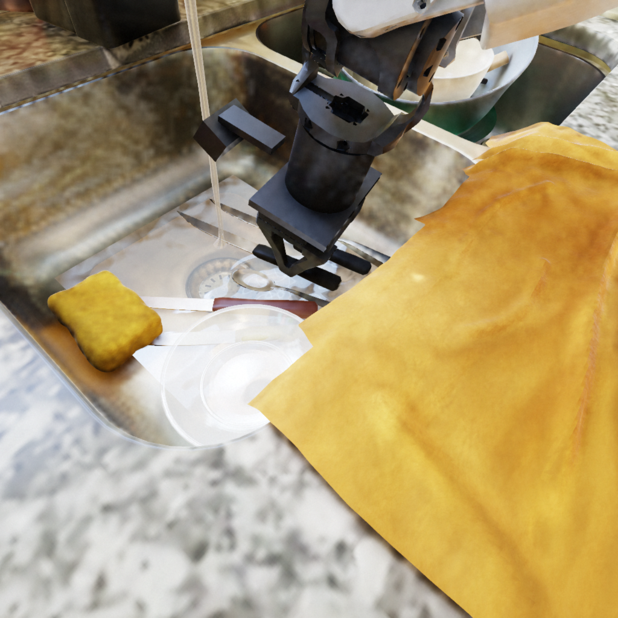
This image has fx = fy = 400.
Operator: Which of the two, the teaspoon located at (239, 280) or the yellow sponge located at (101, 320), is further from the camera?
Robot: My answer is the teaspoon.
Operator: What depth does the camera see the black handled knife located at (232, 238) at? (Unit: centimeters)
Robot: The depth is 41.7 centimetres.
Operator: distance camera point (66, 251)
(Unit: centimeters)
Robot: Maybe 39.5 centimetres.
